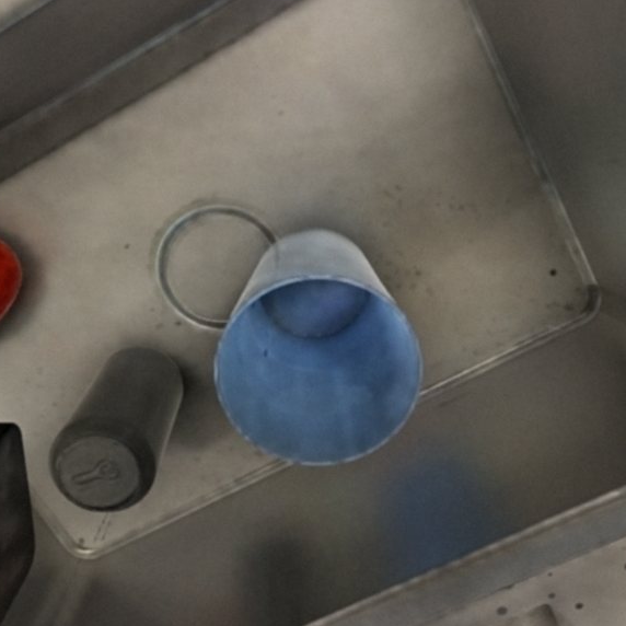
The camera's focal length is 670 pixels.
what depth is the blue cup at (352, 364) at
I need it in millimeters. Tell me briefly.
Approximately 196 millimetres.

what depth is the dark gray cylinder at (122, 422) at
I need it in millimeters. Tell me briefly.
Approximately 174 millimetres.

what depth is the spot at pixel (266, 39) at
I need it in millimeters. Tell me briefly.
Approximately 190 millimetres.

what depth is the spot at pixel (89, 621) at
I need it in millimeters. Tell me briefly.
Approximately 220 millimetres.

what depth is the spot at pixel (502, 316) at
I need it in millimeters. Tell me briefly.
Approximately 222 millimetres.

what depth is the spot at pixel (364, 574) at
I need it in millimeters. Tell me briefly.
Approximately 182 millimetres.

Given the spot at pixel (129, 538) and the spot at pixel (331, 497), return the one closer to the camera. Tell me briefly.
The spot at pixel (331, 497).

